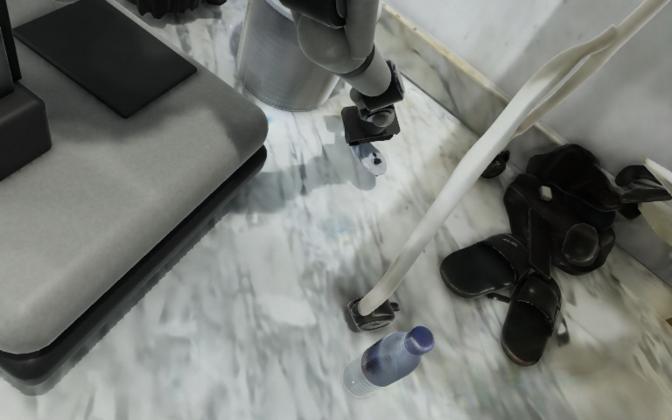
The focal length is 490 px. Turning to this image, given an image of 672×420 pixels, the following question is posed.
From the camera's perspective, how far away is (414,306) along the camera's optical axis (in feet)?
2.966

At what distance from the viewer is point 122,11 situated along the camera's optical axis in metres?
0.756

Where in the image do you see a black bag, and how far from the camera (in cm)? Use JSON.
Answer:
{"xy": [584, 231], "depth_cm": 106.8}

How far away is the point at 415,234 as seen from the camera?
2.385 feet

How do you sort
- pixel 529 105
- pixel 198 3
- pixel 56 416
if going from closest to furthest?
1. pixel 56 416
2. pixel 529 105
3. pixel 198 3

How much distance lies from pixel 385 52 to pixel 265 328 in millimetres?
797

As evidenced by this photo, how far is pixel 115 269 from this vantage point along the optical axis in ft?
1.873

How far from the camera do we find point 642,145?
107.1cm

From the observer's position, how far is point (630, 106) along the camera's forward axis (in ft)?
3.405

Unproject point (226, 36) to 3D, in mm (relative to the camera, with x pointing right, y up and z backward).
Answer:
(-249, 393, -1102)

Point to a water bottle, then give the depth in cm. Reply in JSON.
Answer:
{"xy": [364, 368], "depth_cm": 70.4}

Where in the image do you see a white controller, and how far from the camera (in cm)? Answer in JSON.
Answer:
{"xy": [374, 157], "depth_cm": 95.6}

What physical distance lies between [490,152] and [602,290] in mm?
609

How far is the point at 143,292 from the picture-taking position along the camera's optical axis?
0.740 metres

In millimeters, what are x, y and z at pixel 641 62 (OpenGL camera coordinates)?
(615, 297, -979)

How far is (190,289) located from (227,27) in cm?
64.7

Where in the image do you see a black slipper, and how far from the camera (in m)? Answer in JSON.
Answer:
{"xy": [485, 263], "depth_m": 1.006}

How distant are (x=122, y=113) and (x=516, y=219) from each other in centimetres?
85.4

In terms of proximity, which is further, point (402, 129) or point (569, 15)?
point (402, 129)

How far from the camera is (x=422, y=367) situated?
0.844 m

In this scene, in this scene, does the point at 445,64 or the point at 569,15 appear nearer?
the point at 569,15
